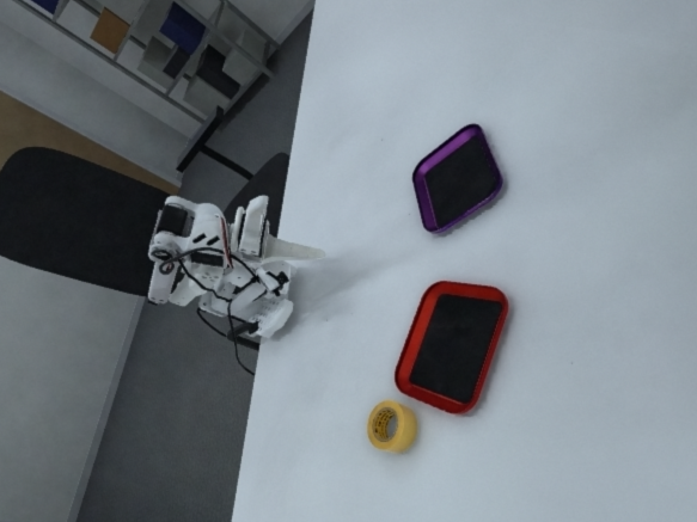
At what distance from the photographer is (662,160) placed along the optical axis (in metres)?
0.324

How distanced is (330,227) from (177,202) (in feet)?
0.686

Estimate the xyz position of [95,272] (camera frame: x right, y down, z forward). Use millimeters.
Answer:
(-714, 37, 1248)

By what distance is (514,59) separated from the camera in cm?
48.4

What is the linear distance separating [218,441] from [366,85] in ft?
5.812

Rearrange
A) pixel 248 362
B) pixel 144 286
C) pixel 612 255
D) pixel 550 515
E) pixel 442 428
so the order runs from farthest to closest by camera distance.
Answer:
pixel 248 362, pixel 144 286, pixel 442 428, pixel 612 255, pixel 550 515

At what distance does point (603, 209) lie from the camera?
339mm

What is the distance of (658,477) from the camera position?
0.245m

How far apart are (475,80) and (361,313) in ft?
0.943

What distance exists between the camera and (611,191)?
0.341 meters

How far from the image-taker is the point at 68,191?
53.75 inches

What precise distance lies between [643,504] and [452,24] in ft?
1.853

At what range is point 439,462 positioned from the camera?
34.3 cm

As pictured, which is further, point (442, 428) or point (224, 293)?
point (224, 293)

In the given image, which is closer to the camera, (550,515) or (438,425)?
(550,515)

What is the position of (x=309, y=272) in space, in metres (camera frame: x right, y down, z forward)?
(-0.054, 0.018, 0.603)

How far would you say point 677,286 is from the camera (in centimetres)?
28.1
